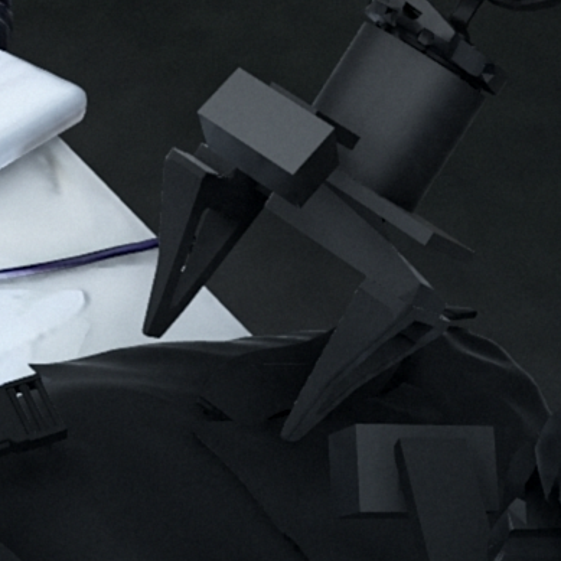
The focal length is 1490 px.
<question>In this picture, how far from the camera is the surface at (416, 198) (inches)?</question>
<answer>~22.8in</answer>
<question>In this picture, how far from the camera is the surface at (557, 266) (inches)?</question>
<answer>~83.9in</answer>
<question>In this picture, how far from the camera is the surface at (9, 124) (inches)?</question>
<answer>~33.5in</answer>
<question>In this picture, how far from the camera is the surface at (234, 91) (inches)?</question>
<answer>~19.9in</answer>
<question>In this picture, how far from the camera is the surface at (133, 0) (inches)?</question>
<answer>~96.7in</answer>
